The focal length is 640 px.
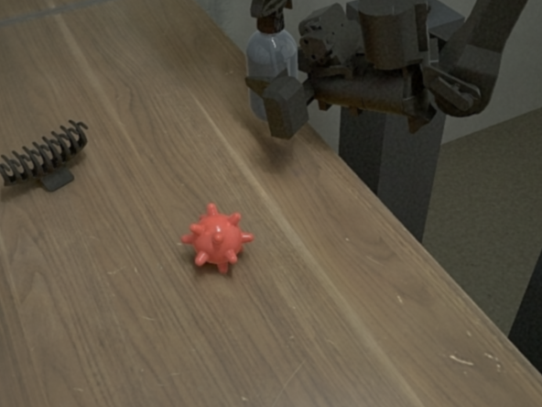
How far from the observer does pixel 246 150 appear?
2.587ft

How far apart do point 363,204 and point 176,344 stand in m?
0.262

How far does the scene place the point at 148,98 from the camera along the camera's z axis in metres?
0.877

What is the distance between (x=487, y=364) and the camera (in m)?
0.561

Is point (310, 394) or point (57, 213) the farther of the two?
point (57, 213)

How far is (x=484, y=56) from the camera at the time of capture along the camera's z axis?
24.43 inches

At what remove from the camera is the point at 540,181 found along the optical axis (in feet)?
6.606

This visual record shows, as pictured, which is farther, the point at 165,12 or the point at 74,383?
the point at 165,12

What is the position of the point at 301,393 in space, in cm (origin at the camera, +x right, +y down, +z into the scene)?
(2.6, 16.4, 54.7)

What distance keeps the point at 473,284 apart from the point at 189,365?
1.312 m

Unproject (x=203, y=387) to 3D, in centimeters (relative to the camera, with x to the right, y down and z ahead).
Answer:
(-5.8, 16.0, 55.5)

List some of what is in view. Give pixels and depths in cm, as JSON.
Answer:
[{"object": "black hair clip", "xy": [48, 175], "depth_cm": 74.7}, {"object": "red spiky ball", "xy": [220, 238], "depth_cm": 60.8}]

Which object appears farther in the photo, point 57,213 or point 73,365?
point 57,213

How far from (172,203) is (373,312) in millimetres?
262

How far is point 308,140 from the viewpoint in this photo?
0.799 m

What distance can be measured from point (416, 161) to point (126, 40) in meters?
0.569

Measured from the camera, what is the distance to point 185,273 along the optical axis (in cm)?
64.9

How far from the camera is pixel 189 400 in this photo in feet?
1.795
